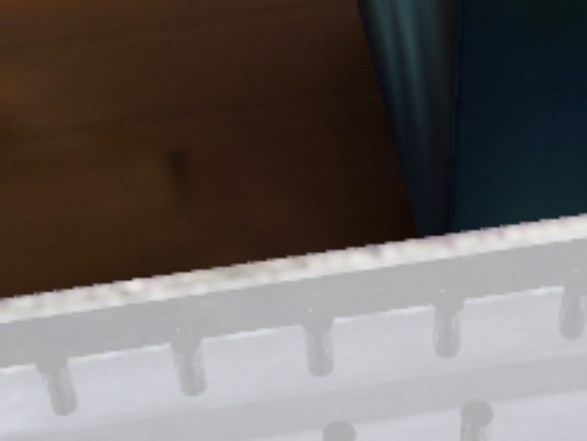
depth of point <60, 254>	1.29m
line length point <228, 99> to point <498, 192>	0.35m
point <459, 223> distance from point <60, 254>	0.34m
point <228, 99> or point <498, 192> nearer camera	point <498, 192>
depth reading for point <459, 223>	1.12m
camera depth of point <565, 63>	1.01m
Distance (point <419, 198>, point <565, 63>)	0.25m
